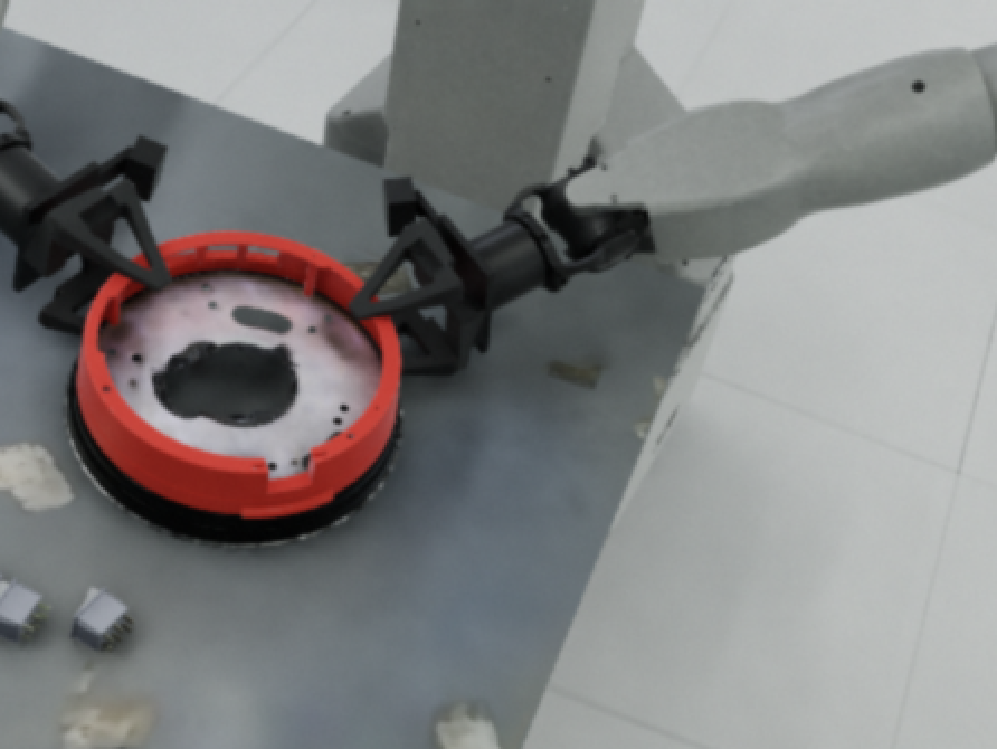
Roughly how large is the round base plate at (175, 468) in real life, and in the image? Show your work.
Real span ≈ 22.9 cm
Opposite edges: (64, 390), (397, 390)
Apparent span = 397 - 64 = 333 px
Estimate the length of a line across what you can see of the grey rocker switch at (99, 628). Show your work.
Real span ≈ 3.4 cm
Opposite edges: (89, 646), (117, 599)
Apparent span = √((117 - 89)² + (646 - 599)²) = 55 px
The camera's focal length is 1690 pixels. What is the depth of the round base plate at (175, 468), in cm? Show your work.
Distance from the camera = focal length × real span / apparent span = 1690 × 22.9 / 333 = 116.2 cm
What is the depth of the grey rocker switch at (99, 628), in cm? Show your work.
Distance from the camera = focal length × real span / apparent span = 1690 × 3.4 / 55 = 104.5 cm
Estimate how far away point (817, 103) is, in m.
1.299
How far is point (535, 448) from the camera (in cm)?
129.4
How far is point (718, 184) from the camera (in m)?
1.283
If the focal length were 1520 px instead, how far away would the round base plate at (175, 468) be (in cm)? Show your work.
Distance from the camera = focal length × real span / apparent span = 1520 × 22.9 / 333 = 104.5 cm
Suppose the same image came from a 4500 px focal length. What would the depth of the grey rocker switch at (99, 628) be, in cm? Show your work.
Distance from the camera = focal length × real span / apparent span = 4500 × 3.4 / 55 = 278.2 cm
